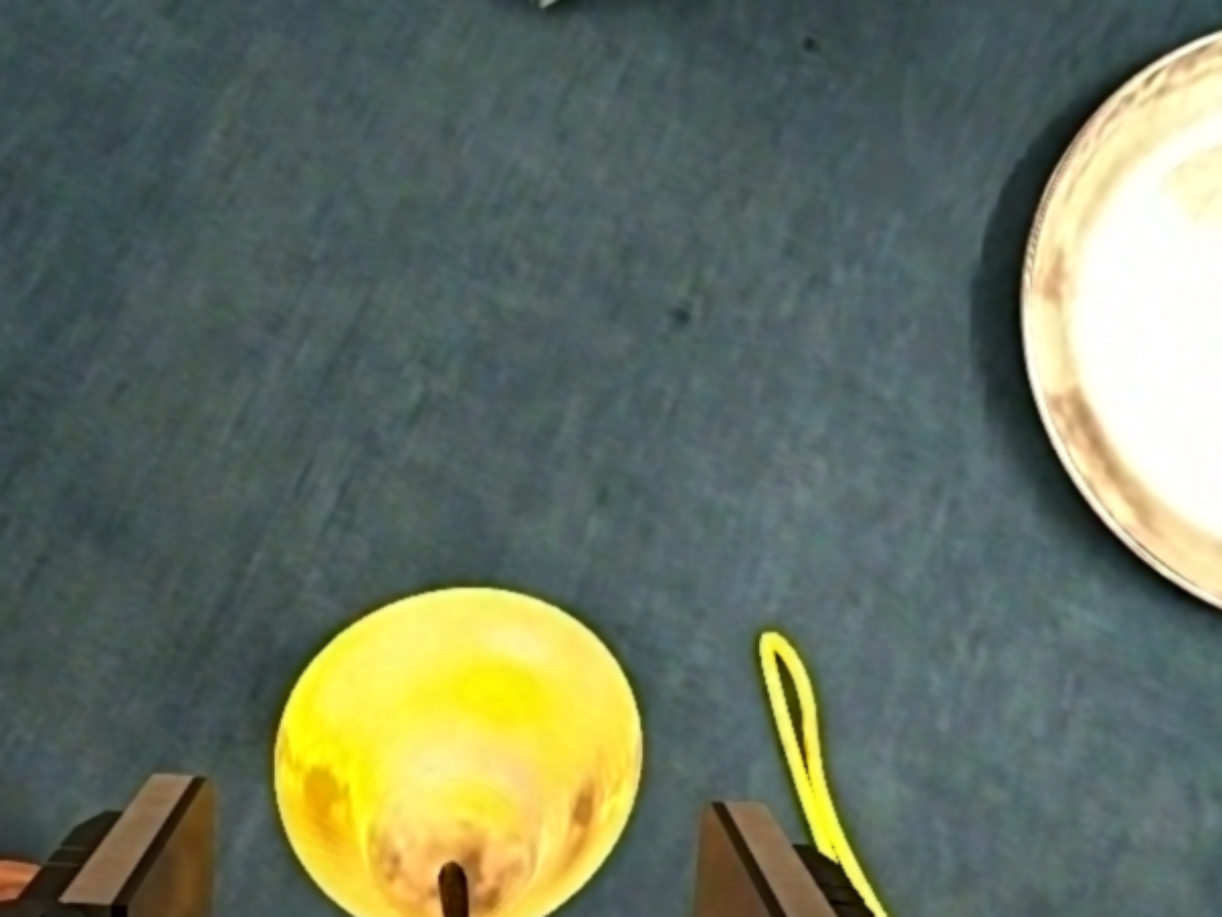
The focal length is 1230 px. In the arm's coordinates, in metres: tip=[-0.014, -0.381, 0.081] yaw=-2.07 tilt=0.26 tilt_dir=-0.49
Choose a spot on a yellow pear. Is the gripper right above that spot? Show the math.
Yellow pear: at (481, 720)
Going straight down, the gripper lands at: (454, 831)
Offset right in the picture ≈ 0.003 m
Offset up in the picture ≈ 0.015 m
Picture right, in the arm's axes = (cos(yaw), sin(yaw)) = (cos(-2.07), sin(-2.07)) = (-0.479, -0.878)
Picture up, in the arm's axes = (-sin(yaw), cos(yaw)) = (0.878, -0.479)
Move = offset right · picture right + offset up · picture up = 0.003 · (-0.479, -0.878) + 0.015 · (0.878, -0.479) = (0.012, -0.010) m
Target = tip + move = (-0.014, -0.381) + (0.012, -0.010) = (-0.002, -0.391) m
Length of the move = √(0.012² + (-0.010)²) = 0.016 m
Lined up (within 0.02 m)? 0.016 < 0.02, so yes
